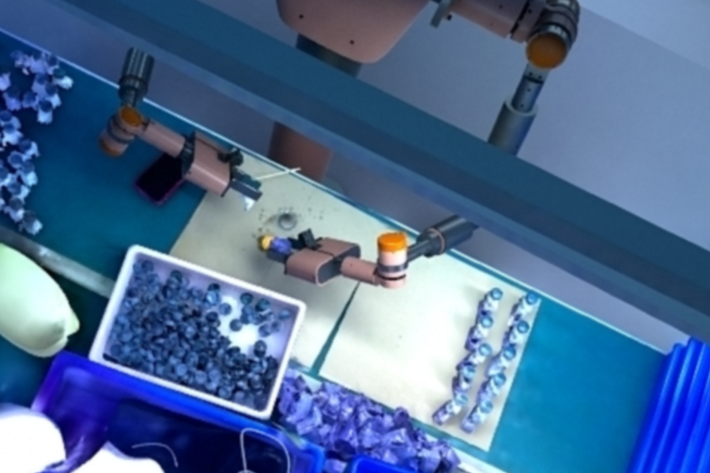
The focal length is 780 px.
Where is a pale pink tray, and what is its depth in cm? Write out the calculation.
Location: (203, 276)
Edges: (109, 301), (287, 362)
Span in pixels = sqrt((287 - 109)^2 + (362 - 301)^2) = 188 px
Real span: about 39.6 cm
Distance from the camera = focal length * real span / span in pixels = 780 * 39.6 / 188 = 164.3 cm
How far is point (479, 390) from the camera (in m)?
1.75
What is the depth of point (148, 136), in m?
1.51
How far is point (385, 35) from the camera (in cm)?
147.2
